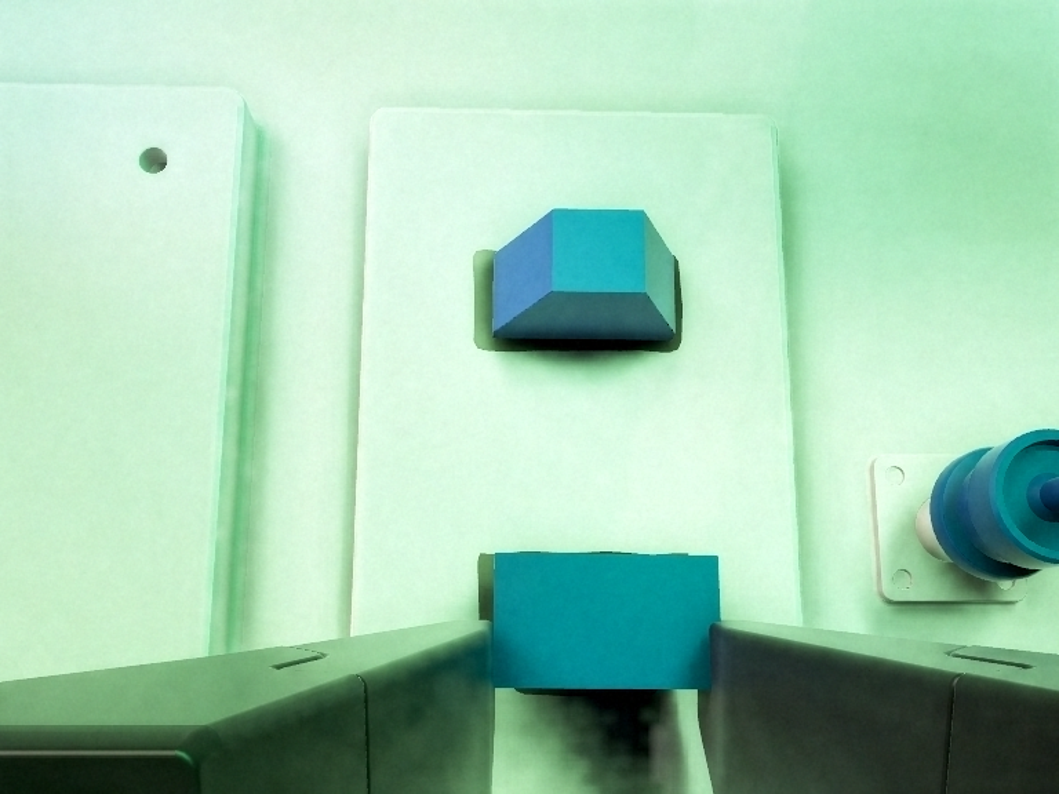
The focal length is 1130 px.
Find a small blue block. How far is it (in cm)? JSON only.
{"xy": [603, 273], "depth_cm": 11.7}
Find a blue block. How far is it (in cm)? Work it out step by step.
Pixel: (659, 612)
Edge pixels: (606, 688), (607, 554)
Apparent size = √((607 − 606)² + (688 − 554)²) = 134 px
Actual size ≈ 1.2 cm
Distance = focal length × actual size / apparent size = 1130 × 1.2 / 134 = 10.1 cm
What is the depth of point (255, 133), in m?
0.143
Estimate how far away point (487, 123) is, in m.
0.138
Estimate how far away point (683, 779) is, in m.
0.121
